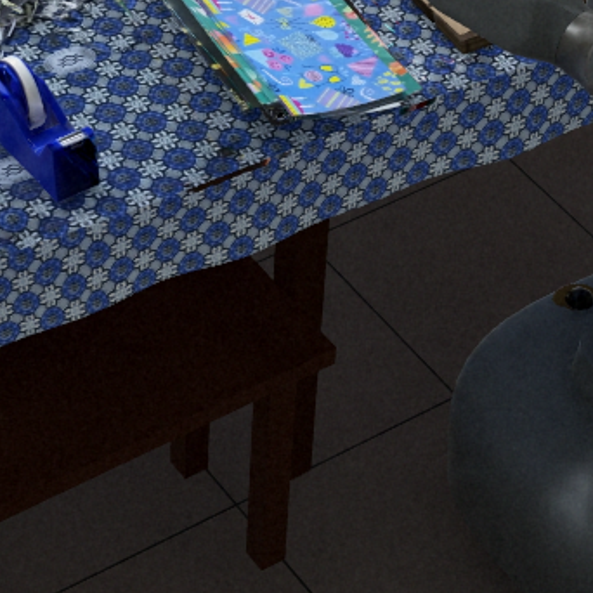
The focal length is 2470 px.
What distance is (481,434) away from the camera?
3377 mm

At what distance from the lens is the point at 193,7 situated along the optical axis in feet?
10.227

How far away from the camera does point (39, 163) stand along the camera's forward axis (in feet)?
9.591

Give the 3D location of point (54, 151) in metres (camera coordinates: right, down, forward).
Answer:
(-0.282, -0.169, 2.878)

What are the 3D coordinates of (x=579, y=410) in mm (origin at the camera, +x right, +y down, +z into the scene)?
(386, 155, 3374)

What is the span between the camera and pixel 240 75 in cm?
302.1

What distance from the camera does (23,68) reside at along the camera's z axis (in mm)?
2924

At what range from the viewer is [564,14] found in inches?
102.44

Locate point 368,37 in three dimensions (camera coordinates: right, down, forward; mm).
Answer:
(92, -330, 3143)

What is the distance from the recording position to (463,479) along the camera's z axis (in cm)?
343.4

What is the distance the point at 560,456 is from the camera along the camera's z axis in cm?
331.9

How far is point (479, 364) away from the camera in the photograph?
3452 mm
